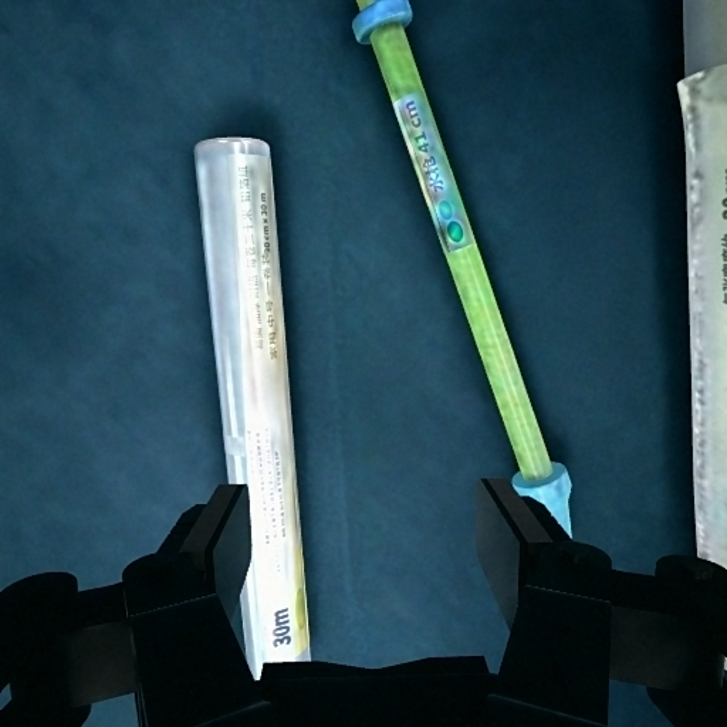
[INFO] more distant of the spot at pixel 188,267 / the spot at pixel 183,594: The spot at pixel 188,267
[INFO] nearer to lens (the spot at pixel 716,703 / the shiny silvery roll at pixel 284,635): The spot at pixel 716,703
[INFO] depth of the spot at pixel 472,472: 35.2 cm
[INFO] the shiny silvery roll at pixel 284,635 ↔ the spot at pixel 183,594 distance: 26.5 cm
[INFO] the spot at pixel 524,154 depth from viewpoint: 32.0 cm
